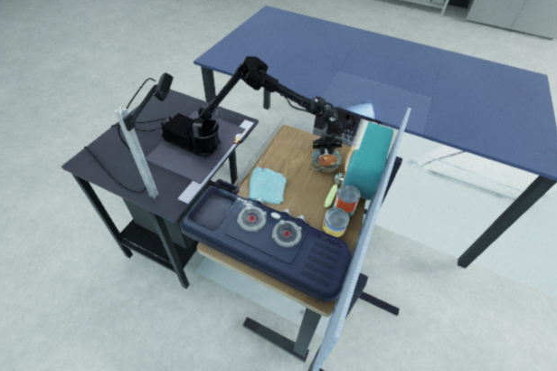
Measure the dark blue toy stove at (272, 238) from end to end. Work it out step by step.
Actual size ≈ 47.8 cm
Edge pixels: (196, 201), (346, 275)
Size in pixels = √((346 − 196)² + (275 − 201)²) = 167 px
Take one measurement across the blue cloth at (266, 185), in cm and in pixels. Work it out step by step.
Actual size ≈ 11.6 cm
Edge pixels: (249, 182), (284, 188)
Size in pixels = √((284 − 249)² + (188 − 182)²) = 36 px
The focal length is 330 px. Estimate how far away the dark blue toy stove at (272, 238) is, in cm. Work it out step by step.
Distance from the camera = focal length × actual size ÷ size in pixels = 330 × 47.8 ÷ 167 = 94.5 cm
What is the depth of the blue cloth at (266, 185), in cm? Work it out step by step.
Distance from the camera = focal length × actual size ÷ size in pixels = 330 × 11.6 ÷ 36 = 106.3 cm
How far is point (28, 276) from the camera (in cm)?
150.7
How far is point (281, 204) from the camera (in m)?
1.028
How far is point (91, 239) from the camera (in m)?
1.647
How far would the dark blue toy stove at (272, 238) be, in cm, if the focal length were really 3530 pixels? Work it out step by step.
Distance from the camera = focal length × actual size ÷ size in pixels = 3530 × 47.8 ÷ 167 = 1010.4 cm
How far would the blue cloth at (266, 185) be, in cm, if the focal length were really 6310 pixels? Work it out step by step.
Distance from the camera = focal length × actual size ÷ size in pixels = 6310 × 11.6 ÷ 36 = 2033.2 cm
